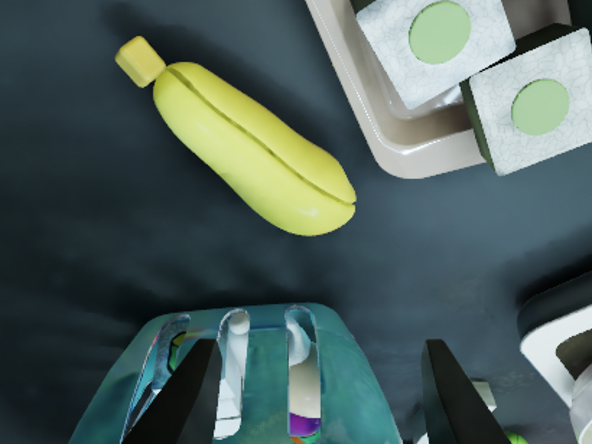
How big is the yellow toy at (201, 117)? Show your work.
Physical span ~ 9.4 cm
Opposite edges: (115, 56), (346, 221)
Span in pixels = sqrt((346 - 115)**2 + (221 - 56)**2) = 284 px
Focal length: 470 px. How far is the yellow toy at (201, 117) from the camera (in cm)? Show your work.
Distance = focal length * physical span / span in pixels = 470 * 9.4 / 284 = 15.6 cm
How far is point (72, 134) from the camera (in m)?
0.175
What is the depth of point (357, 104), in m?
0.164
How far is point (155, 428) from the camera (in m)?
0.088
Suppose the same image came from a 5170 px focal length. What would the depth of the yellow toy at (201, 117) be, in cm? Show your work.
Distance = focal length * physical span / span in pixels = 5170 * 9.4 / 284 = 171.1 cm
